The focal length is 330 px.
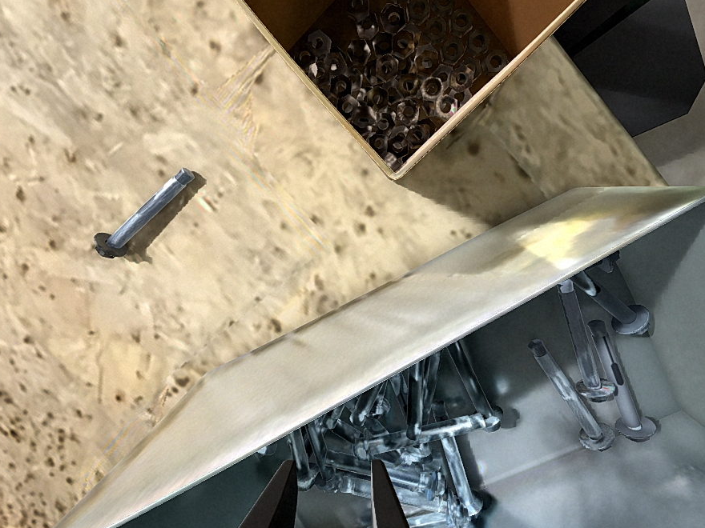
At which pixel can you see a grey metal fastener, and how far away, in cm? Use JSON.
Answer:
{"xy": [587, 418], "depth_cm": 22.4}

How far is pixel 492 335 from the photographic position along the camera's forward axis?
23.2 centimetres

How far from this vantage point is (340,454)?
23.5 centimetres

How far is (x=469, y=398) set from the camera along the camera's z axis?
24.3cm

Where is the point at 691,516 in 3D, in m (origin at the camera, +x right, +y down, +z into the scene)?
(0.184, 0.137, 0.181)

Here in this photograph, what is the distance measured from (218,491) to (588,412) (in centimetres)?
25.4

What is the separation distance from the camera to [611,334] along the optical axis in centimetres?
22.3

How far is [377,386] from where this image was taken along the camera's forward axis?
0.205 m

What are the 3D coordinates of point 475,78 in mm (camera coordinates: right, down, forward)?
(75, -112, 192)

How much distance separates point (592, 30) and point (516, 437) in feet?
2.244

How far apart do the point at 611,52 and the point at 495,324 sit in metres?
0.889

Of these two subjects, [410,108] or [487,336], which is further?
[487,336]

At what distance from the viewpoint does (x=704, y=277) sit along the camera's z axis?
146mm

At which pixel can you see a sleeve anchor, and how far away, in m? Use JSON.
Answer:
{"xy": [386, 444], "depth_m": 0.218}

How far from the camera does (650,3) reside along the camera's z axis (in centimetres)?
70.1

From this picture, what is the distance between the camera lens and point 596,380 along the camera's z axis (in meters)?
0.217

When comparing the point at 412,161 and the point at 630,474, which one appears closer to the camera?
the point at 412,161

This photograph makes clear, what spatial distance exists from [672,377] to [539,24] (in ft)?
0.779

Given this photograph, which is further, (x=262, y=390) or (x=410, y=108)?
(x=410, y=108)
